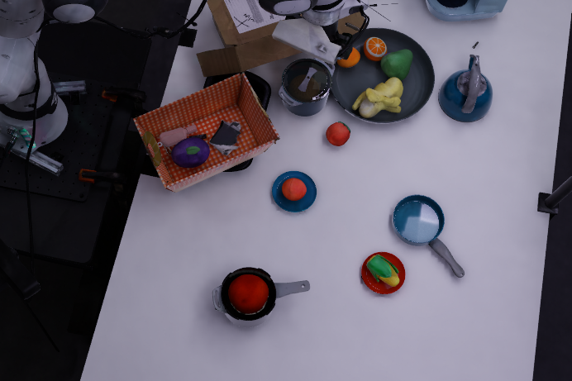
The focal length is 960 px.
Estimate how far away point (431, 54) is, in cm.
228.6
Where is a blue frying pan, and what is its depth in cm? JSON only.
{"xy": [412, 226], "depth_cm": 211.3}
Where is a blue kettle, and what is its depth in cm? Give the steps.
Position in the image: (464, 113)
Edges: (447, 115), (485, 76)
Span in the image = √((485 − 447)² + (115 − 76)²) = 54 px
Actual span ≈ 12.3 cm
Depth = focal length × actual span / span in the image = 960 × 12.3 / 54 = 218.7 cm
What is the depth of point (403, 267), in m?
2.066
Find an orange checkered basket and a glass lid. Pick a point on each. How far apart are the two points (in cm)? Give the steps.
Orange checkered basket: pixel (245, 107), depth ≈ 213.7 cm
Glass lid: pixel (316, 84), depth ≈ 214.7 cm
Offset across the image ≈ 16.8 cm
Depth offset = 214.7 − 213.7 = 1.0 cm
Total distance = √(offset across the image² + depth offset²) = √(16.8² + 1.0²) = 16.8 cm
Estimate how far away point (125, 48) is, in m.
2.323
